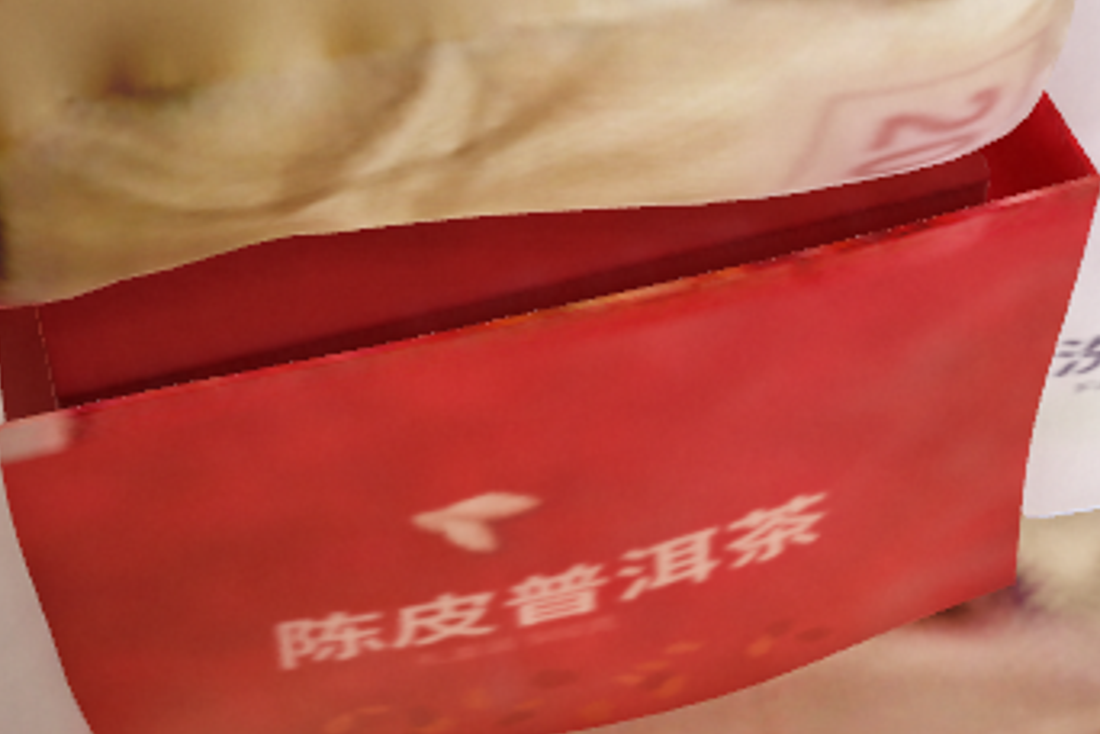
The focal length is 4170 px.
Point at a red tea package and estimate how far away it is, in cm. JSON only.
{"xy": [249, 503], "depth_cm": 89.6}
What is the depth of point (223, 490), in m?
0.889
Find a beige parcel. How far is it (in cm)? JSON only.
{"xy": [159, 14], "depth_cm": 80.5}
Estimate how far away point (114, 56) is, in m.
0.802
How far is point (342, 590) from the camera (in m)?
0.933
